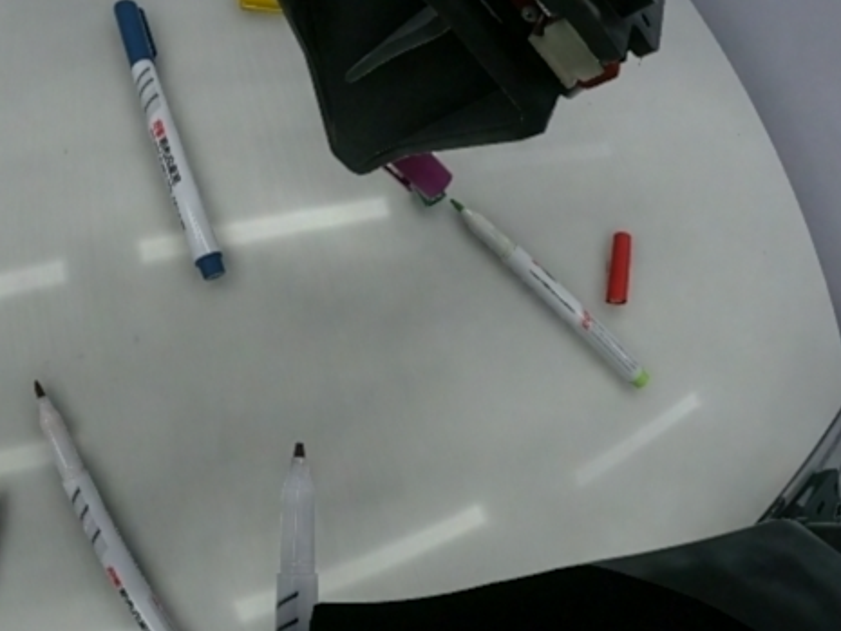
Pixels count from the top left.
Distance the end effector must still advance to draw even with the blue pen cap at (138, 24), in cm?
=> 13.4 centimetres
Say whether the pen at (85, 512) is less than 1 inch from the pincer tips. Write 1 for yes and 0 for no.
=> 0
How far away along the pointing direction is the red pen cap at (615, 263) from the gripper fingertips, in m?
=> 0.156 metres
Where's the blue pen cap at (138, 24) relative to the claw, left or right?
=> left
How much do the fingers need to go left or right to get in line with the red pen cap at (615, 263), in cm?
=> right by 15.0 centimetres
